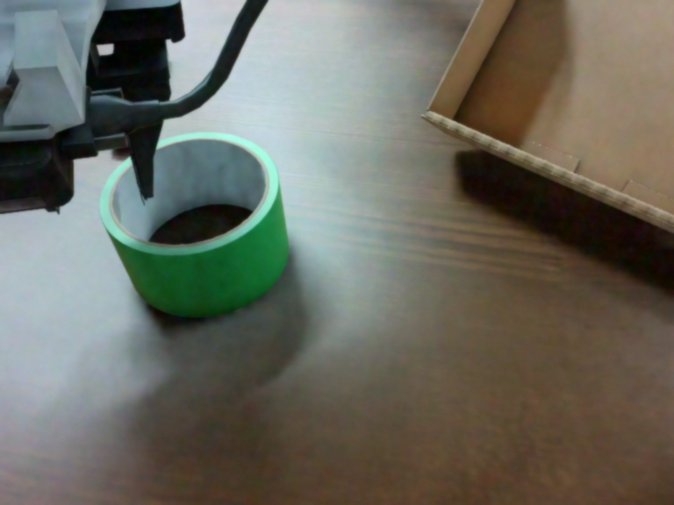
**Question:** Which has more distance from the camera: the green tape roll at pixel [247, 266] or the surface at [276, 120]?
(A) the green tape roll at pixel [247, 266]
(B) the surface at [276, 120]
**Answer:** B

**Question:** ok so the surface at [553, 41] and the surface at [180, 494], which one is further away from the camera in this shot
(A) the surface at [180, 494]
(B) the surface at [553, 41]
**Answer:** B

**Question:** Can you measure the green tape roll at pixel [247, 266] to the surface at [637, 267]?
(A) 20.6 cm
(B) 10.0 cm
**Answer:** A

**Question:** For this image, determine the depth of the surface at [277, 324].
(A) 66.5 cm
(B) 30.5 cm
**Answer:** B

